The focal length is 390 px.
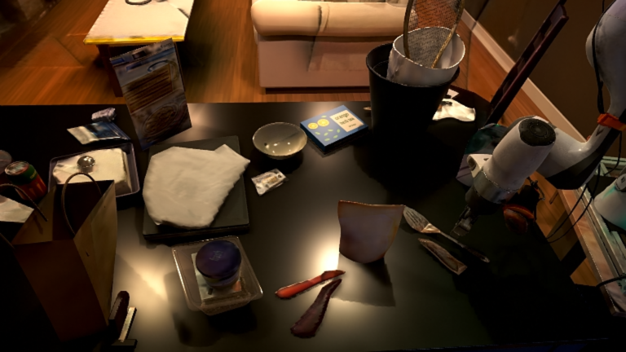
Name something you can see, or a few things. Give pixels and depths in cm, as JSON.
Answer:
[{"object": "white towel", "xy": [201, 180], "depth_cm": 109.7}, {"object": "metal spatula", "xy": [423, 224], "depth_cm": 106.6}, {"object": "tall food box", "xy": [147, 103], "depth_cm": 118.8}, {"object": "round tub", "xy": [231, 280], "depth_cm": 83.3}, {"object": "standing pouch", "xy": [371, 241], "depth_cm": 91.6}, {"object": "brown paper bag", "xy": [63, 231], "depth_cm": 83.1}]

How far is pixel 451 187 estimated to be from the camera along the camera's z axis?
46.67 inches

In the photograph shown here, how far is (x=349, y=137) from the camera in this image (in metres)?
1.302

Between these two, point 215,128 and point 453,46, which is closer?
point 453,46

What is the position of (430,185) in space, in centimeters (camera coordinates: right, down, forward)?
(35.7, 2.8, 118.8)

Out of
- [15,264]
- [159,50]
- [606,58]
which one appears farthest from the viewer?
[159,50]

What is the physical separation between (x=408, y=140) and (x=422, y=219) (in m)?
0.307

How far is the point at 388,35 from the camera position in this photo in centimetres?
264.5

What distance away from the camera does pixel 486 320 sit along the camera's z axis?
0.879m

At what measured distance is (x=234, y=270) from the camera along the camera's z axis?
0.810 m

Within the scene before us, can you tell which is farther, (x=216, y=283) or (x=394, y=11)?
(x=394, y=11)

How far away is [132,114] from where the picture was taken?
1.171m

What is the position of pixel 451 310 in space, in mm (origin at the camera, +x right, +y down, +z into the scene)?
(315, 307, 893)

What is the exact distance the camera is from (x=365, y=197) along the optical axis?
3.746 ft

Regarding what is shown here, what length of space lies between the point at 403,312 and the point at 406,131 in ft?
1.879

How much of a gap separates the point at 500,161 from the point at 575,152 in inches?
5.71

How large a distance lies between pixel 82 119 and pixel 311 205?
2.916 ft

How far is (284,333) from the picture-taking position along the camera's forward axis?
84.2 centimetres
